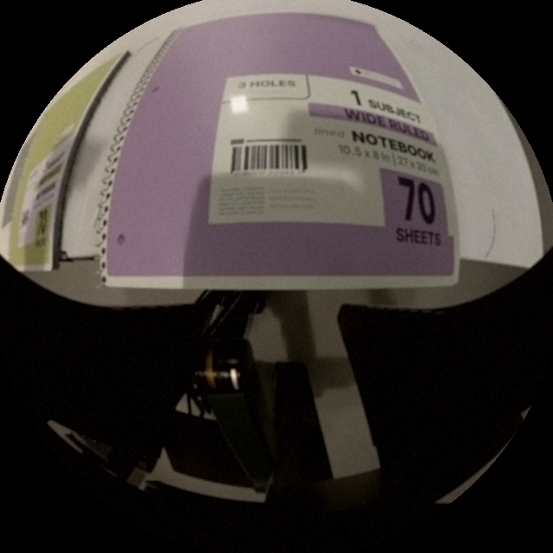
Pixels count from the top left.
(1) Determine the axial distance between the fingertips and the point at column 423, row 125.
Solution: ~4.1 centimeters
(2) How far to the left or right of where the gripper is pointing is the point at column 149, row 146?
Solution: left: 6.6 centimeters
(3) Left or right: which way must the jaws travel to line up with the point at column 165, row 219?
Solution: left
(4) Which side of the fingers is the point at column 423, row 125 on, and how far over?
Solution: right: 9.3 centimeters
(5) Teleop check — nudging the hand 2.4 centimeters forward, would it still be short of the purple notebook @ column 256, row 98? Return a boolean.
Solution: true
